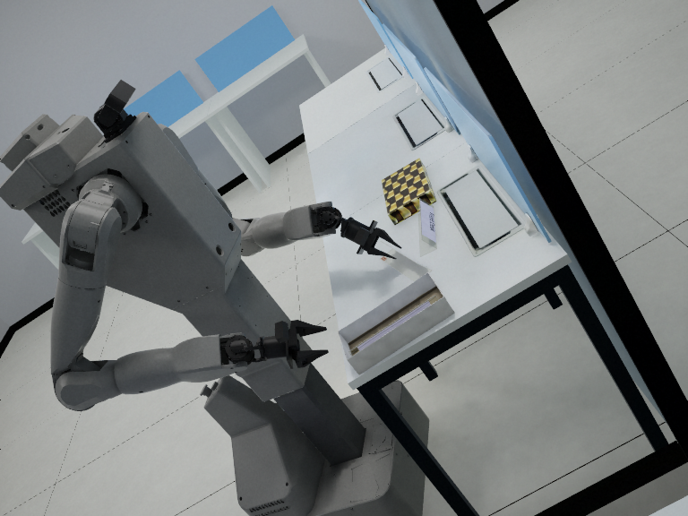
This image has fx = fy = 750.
What's the depth of the blue desk divider at (417,64) in this frame (m)?

2.51

Guess how far the spot at (165,376) is from the lens. Measure in m.

1.86

How far from the camera would you say the spot at (373,431) is (m)?

2.43

